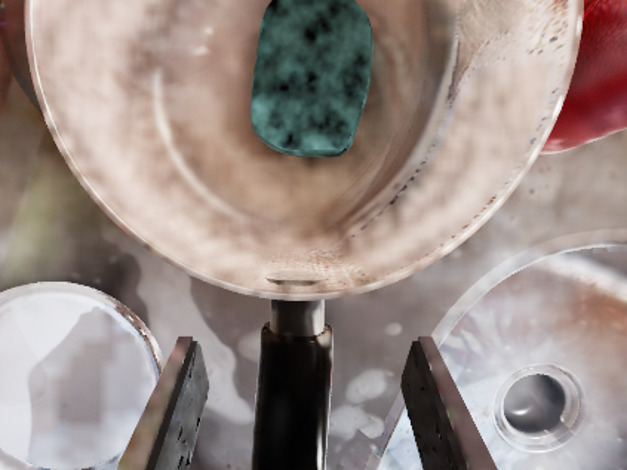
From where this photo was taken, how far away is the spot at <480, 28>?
15.7 cm

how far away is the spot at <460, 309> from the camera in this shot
20.0 cm

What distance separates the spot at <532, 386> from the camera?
39.5 cm

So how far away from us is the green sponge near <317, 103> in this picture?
15.3 cm

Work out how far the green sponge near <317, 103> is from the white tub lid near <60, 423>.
23.6 cm

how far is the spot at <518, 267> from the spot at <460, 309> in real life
4.2 cm

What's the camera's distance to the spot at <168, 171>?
17.4 cm

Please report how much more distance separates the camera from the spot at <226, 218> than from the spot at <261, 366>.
5.5 cm

